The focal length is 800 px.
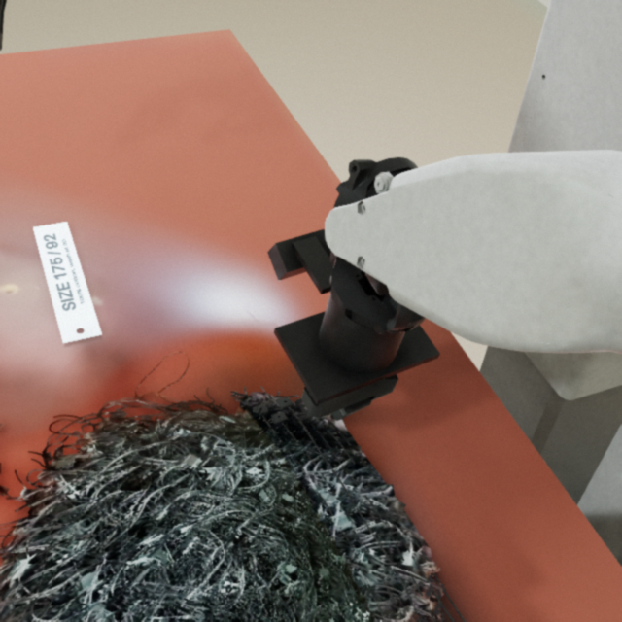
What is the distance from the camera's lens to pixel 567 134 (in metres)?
0.651

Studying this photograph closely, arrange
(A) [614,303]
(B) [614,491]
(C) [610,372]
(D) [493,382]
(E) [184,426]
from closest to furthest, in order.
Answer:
(A) [614,303], (E) [184,426], (C) [610,372], (D) [493,382], (B) [614,491]

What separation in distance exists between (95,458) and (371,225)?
303 millimetres

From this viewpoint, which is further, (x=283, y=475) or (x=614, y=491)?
(x=614, y=491)

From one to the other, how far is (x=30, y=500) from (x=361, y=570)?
24.4cm

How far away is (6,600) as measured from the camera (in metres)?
0.528

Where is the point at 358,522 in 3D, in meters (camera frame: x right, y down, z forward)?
(0.034, 0.151, 0.573)

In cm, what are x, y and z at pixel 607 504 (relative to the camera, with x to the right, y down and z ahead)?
(38.3, 25.0, 103.7)

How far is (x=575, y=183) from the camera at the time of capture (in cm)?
33.4

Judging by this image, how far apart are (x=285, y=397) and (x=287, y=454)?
0.073 meters

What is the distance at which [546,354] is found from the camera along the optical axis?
2.442ft

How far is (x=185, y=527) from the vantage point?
53.7 cm

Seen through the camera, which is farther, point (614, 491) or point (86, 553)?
point (614, 491)

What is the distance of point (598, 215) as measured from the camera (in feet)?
1.075

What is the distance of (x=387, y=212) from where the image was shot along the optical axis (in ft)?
1.382

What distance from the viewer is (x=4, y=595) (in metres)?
0.529

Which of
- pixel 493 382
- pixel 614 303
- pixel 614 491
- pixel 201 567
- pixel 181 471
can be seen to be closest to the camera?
pixel 614 303

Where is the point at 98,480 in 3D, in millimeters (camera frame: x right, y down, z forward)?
(-152, 122, 576)

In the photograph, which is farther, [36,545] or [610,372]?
[610,372]

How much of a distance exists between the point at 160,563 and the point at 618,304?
0.339 meters

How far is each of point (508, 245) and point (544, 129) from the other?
0.356 meters

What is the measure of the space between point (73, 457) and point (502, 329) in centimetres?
37.6

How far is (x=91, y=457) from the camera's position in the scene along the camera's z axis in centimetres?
60.7
